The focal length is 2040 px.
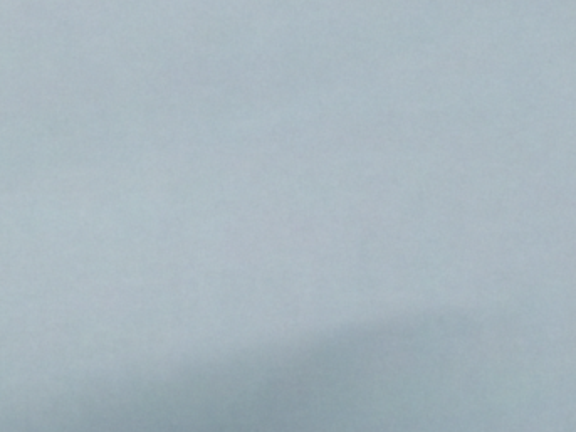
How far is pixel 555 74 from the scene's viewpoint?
0.532 feet

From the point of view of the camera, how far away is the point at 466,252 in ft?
0.552

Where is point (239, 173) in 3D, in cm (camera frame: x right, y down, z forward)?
(-0.4, -0.3, 16.4)

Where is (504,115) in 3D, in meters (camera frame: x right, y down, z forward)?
(0.017, -0.008, 0.163)

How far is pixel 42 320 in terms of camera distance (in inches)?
6.64

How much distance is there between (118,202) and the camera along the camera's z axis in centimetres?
16.4

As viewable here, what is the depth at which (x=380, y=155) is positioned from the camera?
16.4 cm

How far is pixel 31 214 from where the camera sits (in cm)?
16.4

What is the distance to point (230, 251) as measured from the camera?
0.167 meters

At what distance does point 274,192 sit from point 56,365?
24 millimetres

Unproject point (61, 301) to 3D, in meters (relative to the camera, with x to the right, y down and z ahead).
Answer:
(-0.019, 0.007, 0.168)

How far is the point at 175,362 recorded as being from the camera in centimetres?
17.1

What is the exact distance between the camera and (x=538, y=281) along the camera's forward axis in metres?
0.170
